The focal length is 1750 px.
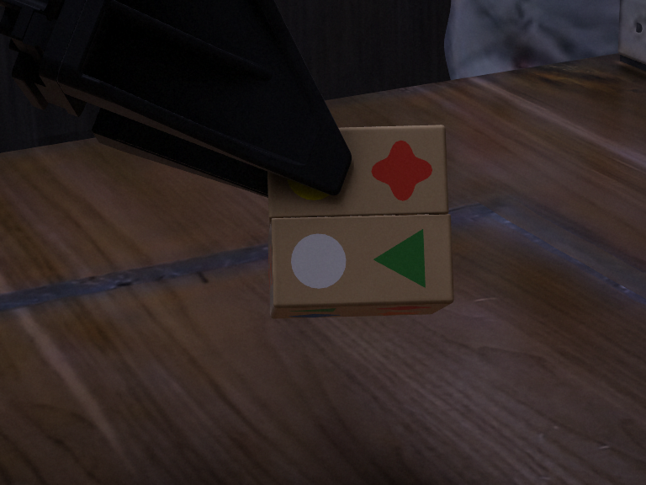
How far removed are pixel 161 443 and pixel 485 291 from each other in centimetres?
18.4

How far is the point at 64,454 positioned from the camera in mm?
628

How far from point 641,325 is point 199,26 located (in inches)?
11.89

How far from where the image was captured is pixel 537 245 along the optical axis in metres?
0.805

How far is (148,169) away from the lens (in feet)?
3.063

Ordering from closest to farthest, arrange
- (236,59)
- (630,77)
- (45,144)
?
1. (236,59)
2. (630,77)
3. (45,144)

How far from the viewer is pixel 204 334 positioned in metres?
0.724

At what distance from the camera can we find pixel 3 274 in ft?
2.616

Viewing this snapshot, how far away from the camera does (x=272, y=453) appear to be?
62.3 centimetres

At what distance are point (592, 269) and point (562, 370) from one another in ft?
0.355

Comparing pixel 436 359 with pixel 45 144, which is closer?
pixel 436 359

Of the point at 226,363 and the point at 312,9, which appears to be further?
the point at 312,9

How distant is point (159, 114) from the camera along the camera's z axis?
0.465 meters

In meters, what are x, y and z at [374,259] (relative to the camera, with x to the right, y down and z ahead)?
(0.014, 0.005, 0.480)

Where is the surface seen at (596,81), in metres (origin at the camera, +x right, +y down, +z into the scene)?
(0.165, -0.097, 1.060)

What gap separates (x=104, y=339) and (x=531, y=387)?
17.9 cm

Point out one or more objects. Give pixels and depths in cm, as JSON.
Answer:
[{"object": "puzzle cube", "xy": [380, 217], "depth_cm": 48.1}]

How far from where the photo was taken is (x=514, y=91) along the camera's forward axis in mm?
1047
